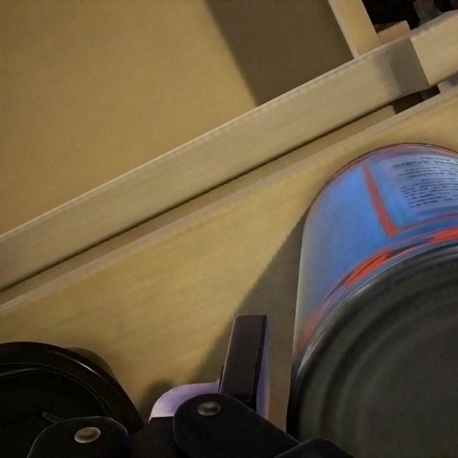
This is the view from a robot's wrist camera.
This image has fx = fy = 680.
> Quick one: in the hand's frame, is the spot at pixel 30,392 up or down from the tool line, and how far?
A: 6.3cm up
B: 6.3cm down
B
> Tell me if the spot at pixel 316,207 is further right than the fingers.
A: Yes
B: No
B
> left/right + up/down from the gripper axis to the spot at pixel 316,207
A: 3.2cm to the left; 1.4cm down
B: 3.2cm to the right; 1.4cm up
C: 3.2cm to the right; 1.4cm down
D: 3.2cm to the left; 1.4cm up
D
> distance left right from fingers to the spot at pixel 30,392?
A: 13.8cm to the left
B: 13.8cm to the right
A
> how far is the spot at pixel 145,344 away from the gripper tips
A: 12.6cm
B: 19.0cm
A
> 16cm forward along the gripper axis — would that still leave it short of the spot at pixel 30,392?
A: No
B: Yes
A
